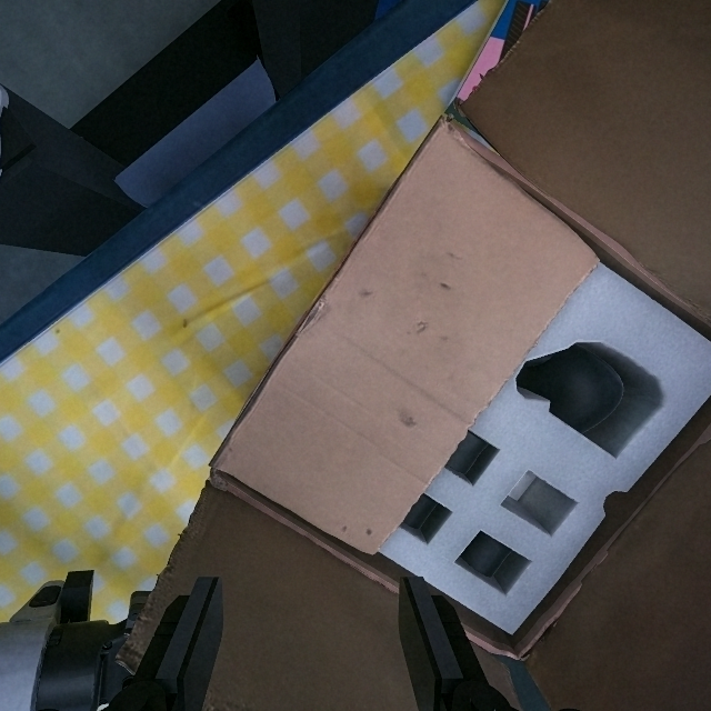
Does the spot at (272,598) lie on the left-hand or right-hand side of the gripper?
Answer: left
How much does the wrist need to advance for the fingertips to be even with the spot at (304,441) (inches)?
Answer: about 7.9 inches
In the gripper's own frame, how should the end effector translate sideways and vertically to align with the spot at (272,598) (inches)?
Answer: 1.0 inches to the left, then 4.0 inches down
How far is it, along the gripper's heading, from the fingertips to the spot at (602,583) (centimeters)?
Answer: about 19.1 centimeters
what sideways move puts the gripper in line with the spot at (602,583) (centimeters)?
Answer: 24.0 centimeters to the right
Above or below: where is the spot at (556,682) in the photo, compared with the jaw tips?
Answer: below
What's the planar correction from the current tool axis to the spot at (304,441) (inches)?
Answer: 0.3 inches to the left, then 0.8 inches down
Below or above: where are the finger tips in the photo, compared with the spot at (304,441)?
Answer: below
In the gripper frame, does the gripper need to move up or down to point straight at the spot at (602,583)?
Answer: down
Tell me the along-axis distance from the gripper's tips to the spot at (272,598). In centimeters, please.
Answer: about 12.6 centimeters
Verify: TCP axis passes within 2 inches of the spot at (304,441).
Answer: yes
